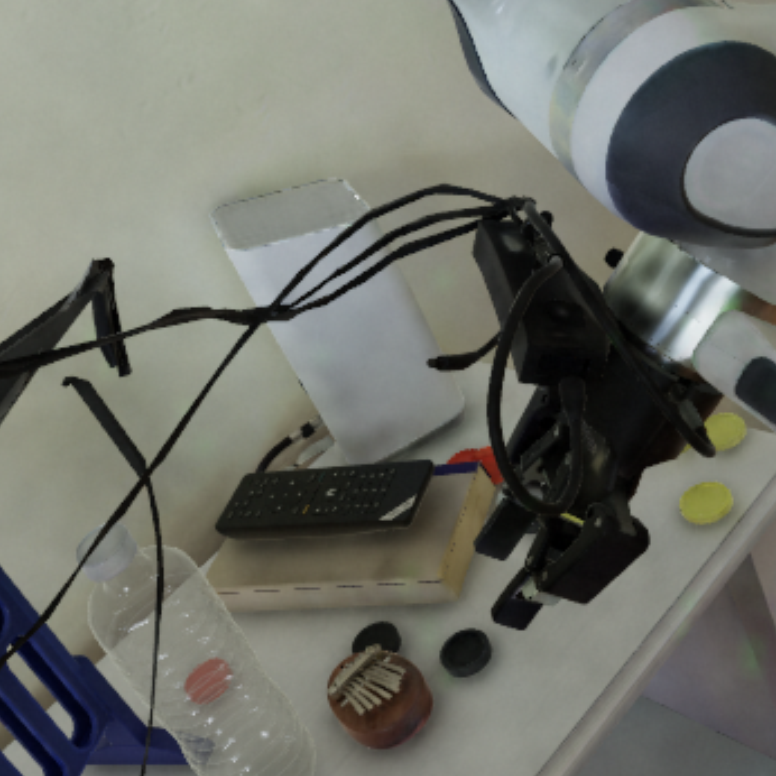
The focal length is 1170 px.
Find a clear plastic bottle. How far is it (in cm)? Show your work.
Pixel: (232, 725)
Edges: (157, 722), (255, 655)
Span in the image = √((255 − 157)² + (722 − 655)²) = 119 px
True span ≈ 6.0 cm
Depth = focal length × true span ÷ span in the image = 1170 × 6.0 ÷ 119 = 59.0 cm
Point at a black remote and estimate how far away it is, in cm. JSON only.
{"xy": [306, 514], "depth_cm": 79.7}
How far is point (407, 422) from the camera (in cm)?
88.2
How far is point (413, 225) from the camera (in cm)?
63.0
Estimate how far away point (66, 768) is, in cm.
67.3
